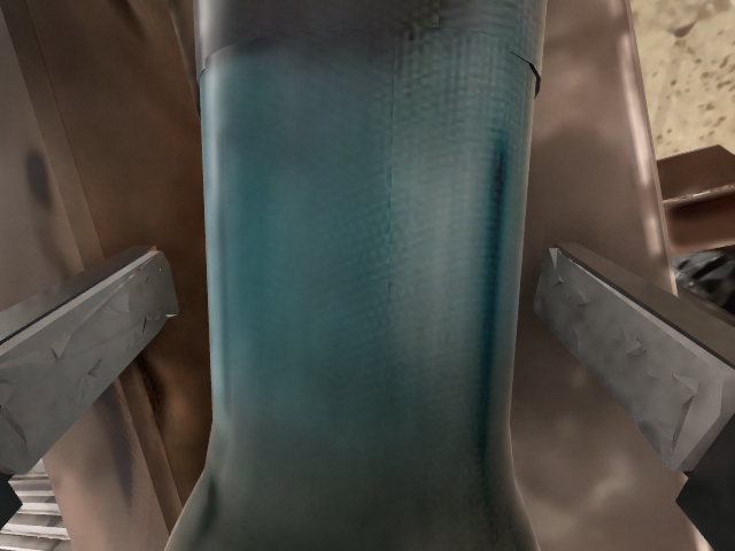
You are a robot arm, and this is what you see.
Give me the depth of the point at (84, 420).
0.089 m
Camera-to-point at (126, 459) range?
0.085 m
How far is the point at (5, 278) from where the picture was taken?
0.090 m
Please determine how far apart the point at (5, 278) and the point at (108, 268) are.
0.057 m
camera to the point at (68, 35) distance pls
0.082 m
